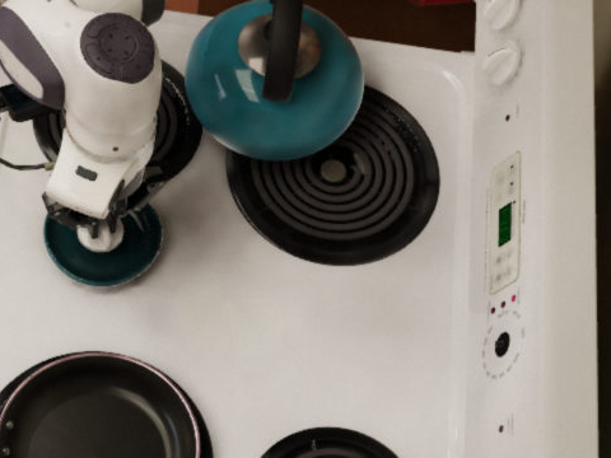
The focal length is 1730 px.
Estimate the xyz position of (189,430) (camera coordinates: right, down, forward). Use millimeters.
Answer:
(-120, 207, 1780)

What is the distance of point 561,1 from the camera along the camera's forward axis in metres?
1.856

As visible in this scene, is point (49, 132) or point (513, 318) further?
point (49, 132)

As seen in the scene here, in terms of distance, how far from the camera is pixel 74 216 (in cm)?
182.3

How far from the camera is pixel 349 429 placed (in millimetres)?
1851

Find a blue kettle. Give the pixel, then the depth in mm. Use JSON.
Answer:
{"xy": [290, 104], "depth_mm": 1911}

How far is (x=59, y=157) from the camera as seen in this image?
5.492ft

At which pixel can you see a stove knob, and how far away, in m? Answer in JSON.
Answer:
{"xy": [502, 56], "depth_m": 1.862}

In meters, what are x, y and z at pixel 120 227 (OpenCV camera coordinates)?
(-0.202, -0.002, 1.890)

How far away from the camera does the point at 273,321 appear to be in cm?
189.8

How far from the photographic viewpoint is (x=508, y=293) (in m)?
1.742

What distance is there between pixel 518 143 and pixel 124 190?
1.358ft

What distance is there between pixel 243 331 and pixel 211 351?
0.043m

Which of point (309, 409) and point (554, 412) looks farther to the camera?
point (309, 409)

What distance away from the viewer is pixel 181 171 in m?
1.969

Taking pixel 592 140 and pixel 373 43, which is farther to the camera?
pixel 373 43

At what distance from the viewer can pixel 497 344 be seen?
5.636 ft

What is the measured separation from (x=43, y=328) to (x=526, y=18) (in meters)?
0.618

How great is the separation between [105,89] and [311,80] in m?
0.400
